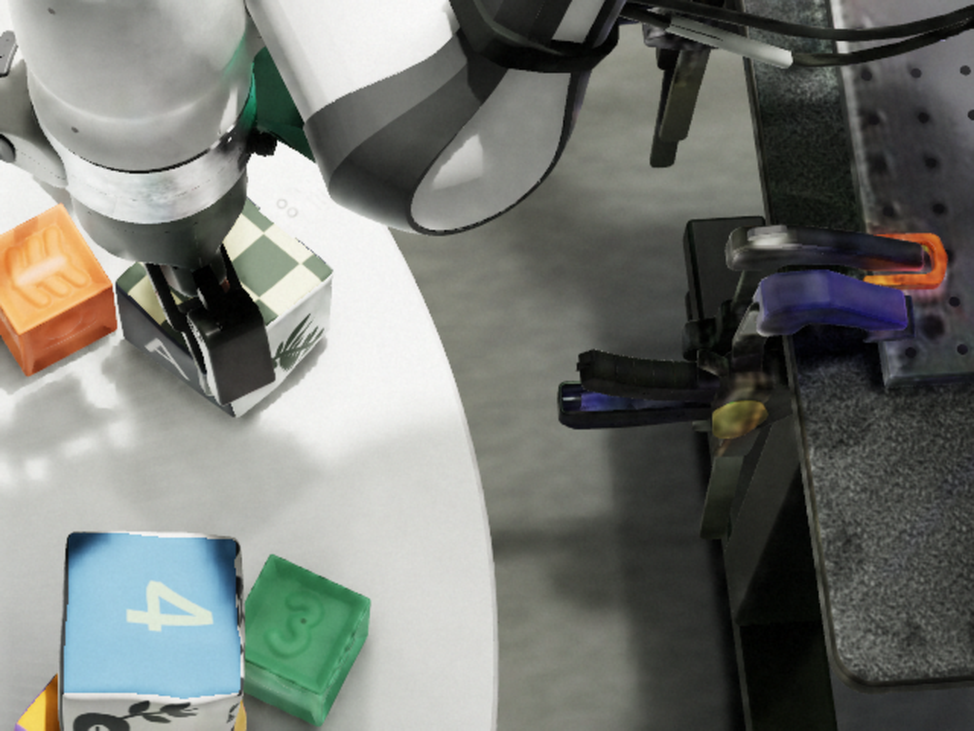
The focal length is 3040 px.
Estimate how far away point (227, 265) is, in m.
1.31
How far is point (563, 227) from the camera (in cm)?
243.3
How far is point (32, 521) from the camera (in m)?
1.52
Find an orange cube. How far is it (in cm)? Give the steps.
Pixel: (73, 287)
Endpoints: (13, 228), (78, 350)
Size in the image = √((78 − 13)² + (350 − 228)²) = 138 px
True size ≈ 7.4 cm
Depth = focal length × true size / size in the image = 3040 × 7.4 / 138 = 163.0 cm
